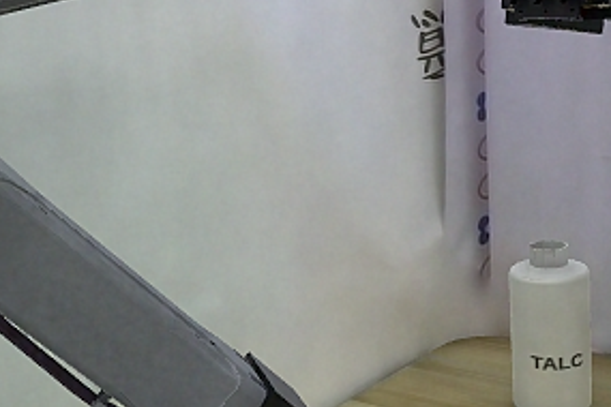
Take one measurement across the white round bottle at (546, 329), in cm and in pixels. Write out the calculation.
Actual size ≈ 6.7 cm
Endpoints: (510, 331), (589, 328)
Apparent size = sqrt((589 - 510)^2 + (331 - 328)^2) = 79 px
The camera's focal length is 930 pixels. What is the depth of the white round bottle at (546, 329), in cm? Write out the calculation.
Depth = focal length * actual size / apparent size = 930 * 6.7 / 79 = 78.9 cm
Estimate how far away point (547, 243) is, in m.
0.81
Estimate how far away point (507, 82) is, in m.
0.94
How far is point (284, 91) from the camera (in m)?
0.77
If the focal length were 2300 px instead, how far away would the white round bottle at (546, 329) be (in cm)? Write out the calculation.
Depth = focal length * actual size / apparent size = 2300 * 6.7 / 79 = 195.1 cm
